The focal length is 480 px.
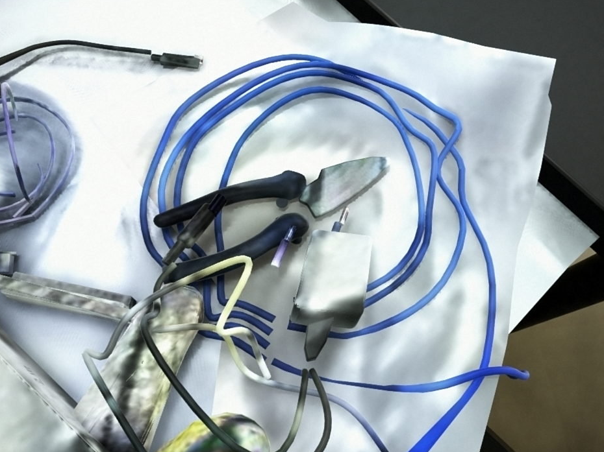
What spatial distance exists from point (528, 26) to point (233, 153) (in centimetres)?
24.8

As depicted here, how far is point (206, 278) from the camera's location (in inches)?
11.66

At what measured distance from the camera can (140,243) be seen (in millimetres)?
316

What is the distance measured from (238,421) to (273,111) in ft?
0.699

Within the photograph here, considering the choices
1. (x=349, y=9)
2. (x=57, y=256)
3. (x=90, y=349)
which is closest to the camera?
(x=90, y=349)

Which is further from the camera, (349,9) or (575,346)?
(575,346)

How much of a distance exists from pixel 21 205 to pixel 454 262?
0.284 m

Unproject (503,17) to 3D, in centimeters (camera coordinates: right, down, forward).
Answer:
(15.7, -16.2, 37.2)

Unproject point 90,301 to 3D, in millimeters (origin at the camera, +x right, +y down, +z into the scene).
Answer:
(-121, 43, 276)

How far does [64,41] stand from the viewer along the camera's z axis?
1.192 feet

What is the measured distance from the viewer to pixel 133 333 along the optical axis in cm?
26.5

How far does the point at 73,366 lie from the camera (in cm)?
28.6

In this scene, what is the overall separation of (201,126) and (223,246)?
9.4 cm

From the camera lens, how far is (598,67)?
0.359 m

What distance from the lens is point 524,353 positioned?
39.76 inches

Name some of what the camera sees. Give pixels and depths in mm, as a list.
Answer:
- cutters (350,176): 335 mm
- blue cable coil (430,387): 290 mm
- long narrow bar (110,307): 275 mm

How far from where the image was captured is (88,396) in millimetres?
255

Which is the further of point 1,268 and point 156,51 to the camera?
point 156,51
